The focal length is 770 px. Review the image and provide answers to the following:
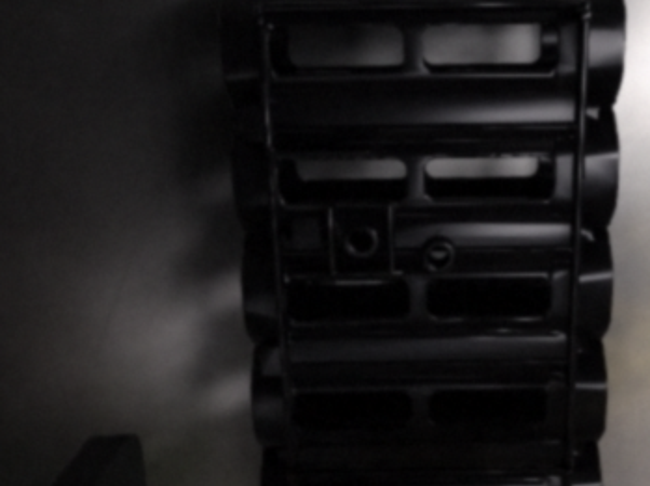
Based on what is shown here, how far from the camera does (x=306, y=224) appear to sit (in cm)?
12.9

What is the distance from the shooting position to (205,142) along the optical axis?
152 mm

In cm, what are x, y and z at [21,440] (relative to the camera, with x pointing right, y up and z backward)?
(-6.4, -4.2, -17.7)

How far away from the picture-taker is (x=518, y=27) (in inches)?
5.41

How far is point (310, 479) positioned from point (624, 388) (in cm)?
6.7

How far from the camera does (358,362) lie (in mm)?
138

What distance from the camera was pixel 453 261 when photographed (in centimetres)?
12.8

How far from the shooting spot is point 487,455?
0.461ft

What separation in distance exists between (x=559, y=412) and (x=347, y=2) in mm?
80

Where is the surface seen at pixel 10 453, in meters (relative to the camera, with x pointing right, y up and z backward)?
(-0.066, -0.045, -0.178)

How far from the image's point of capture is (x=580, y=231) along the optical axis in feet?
0.407

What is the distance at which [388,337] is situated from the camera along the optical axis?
0.136 metres

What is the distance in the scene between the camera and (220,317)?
162mm

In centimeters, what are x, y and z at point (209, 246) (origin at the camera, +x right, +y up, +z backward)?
(-2.2, -0.1, -15.8)
